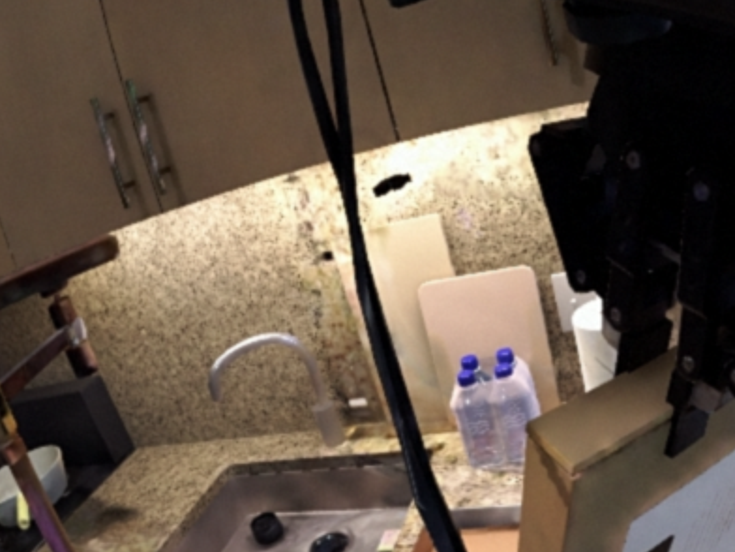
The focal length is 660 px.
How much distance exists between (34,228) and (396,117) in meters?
0.747

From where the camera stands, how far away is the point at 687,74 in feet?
0.437

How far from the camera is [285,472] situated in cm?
139.1

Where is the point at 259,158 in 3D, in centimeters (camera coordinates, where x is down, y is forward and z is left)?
(-17.4, 96.5, 16.1)

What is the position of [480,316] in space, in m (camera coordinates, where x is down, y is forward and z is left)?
(0.074, 1.207, -0.210)

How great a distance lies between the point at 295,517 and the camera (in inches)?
55.19

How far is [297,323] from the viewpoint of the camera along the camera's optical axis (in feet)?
4.554

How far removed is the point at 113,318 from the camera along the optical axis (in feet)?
5.139

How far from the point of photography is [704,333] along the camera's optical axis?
0.172m

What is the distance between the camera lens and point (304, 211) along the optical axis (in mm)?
1295

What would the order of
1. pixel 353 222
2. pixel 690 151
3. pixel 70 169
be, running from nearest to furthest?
pixel 690 151, pixel 353 222, pixel 70 169

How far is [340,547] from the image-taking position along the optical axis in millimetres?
1288

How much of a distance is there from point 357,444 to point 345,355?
0.186 m

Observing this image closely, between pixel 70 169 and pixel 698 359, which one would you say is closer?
pixel 698 359

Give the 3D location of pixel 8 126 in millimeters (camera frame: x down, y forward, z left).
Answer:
(-296, 1116, 684)

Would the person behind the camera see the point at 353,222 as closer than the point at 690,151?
No

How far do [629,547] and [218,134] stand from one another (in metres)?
0.877

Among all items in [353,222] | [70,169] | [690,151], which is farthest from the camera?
[70,169]

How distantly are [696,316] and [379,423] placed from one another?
1.272 meters

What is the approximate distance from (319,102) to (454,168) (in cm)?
100.0

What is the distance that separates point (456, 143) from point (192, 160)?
45.6 cm

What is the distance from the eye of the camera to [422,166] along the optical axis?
1.186 metres

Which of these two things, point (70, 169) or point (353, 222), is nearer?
point (353, 222)
